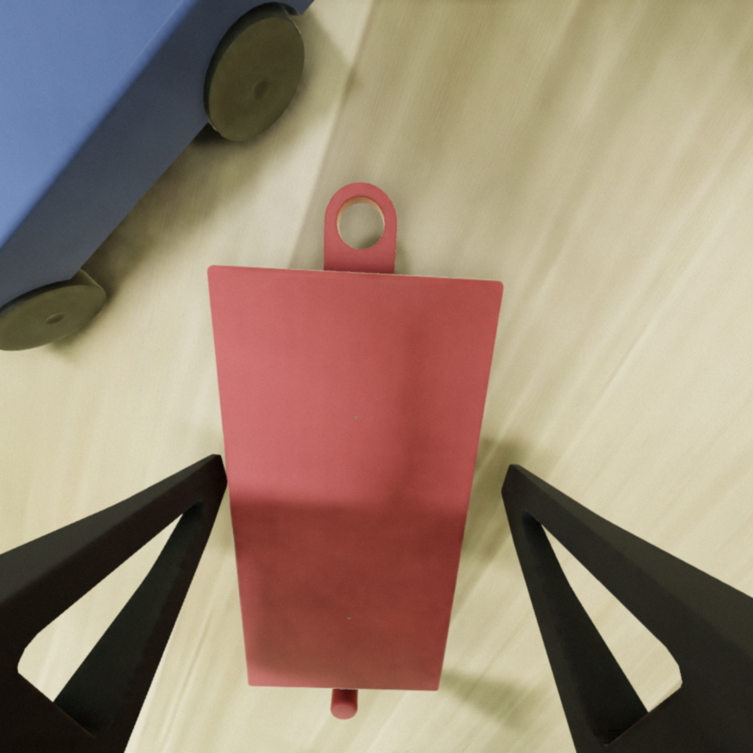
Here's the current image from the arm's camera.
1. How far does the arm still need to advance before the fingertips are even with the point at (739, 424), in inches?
1
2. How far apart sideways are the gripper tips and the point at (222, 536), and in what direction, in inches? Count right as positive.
-3
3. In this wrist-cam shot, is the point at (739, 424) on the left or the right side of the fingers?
right
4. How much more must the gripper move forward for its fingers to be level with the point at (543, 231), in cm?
4
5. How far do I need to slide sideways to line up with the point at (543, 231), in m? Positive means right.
0.06
